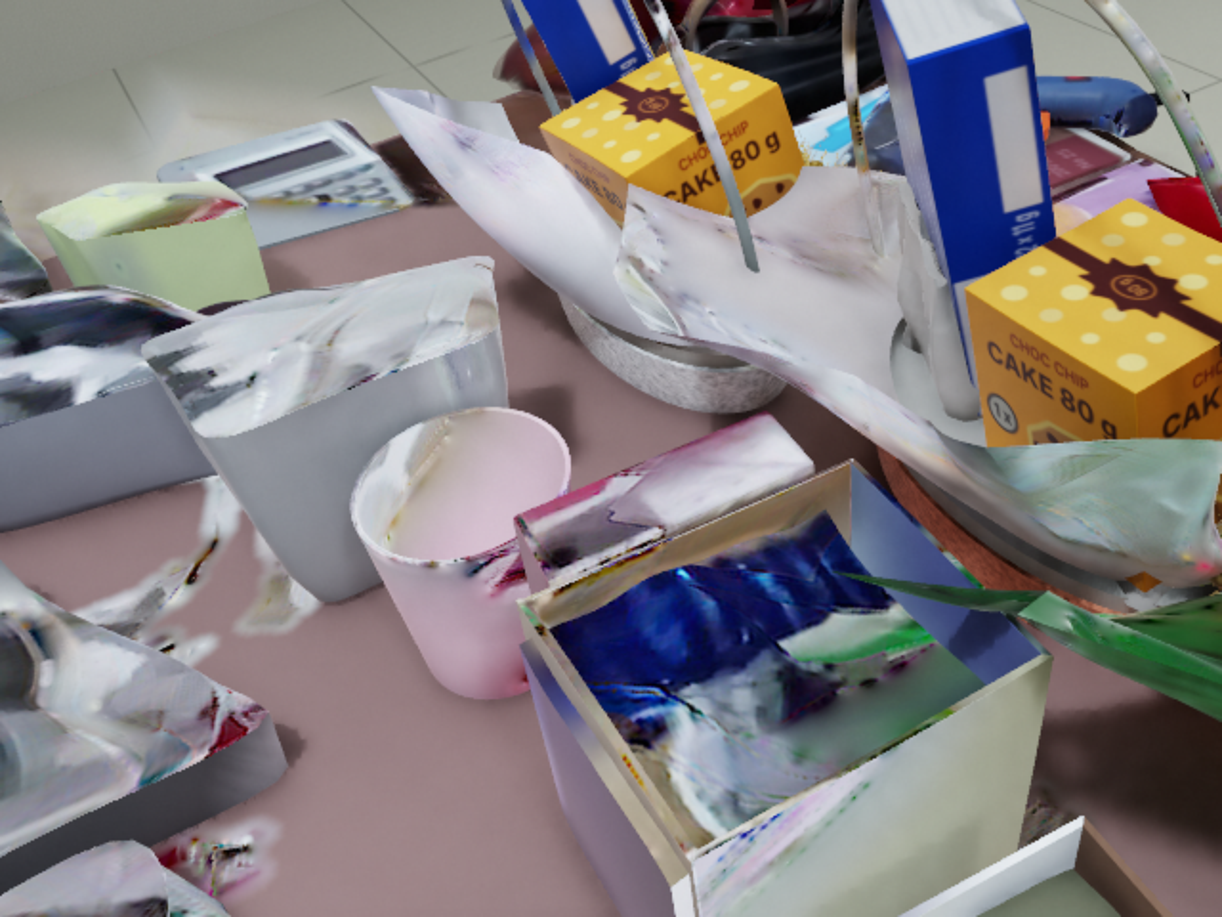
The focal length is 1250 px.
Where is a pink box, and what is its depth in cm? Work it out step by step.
Position in the image: (736, 465)
Opposite edges: (521, 556), (793, 441)
Size in pixels = sqrt((793 - 521)**2 + (556 - 441)**2) = 295 px
Actual size ~ 10.6 cm
Distance from the camera = focal length * actual size / size in pixels = 1250 * 10.6 / 295 = 44.9 cm
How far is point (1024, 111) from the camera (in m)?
0.45
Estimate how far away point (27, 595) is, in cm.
56.2
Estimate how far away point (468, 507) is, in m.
0.56
